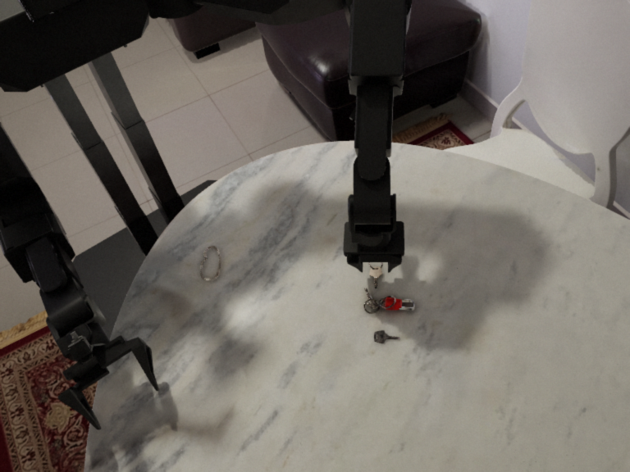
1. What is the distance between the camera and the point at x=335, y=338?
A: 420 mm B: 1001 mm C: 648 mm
B
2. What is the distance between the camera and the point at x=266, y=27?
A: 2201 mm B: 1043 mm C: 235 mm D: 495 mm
A
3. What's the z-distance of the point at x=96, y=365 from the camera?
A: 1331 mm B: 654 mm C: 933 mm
C
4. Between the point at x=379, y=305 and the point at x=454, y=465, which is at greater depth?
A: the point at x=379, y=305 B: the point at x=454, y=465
A
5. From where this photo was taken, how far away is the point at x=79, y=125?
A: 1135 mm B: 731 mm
A
